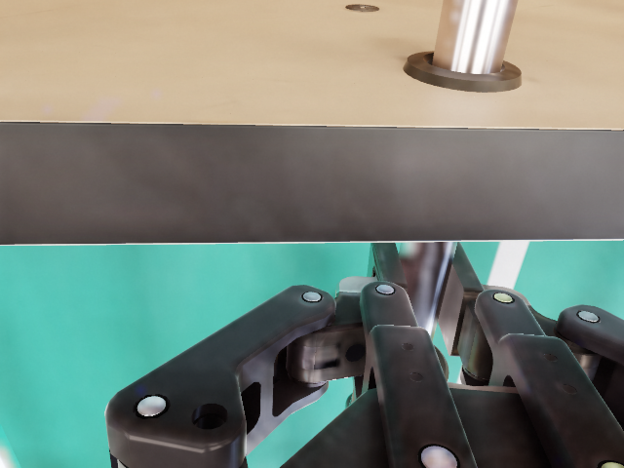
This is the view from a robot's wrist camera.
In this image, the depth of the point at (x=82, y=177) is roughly 9.1 centimetres.
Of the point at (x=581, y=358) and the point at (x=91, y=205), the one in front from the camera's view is the point at (x=91, y=205).
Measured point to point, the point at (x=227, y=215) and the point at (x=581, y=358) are 8.8 centimetres apart.
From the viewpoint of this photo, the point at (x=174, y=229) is 9.8 centimetres away.
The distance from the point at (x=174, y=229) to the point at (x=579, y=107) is 8.6 centimetres.
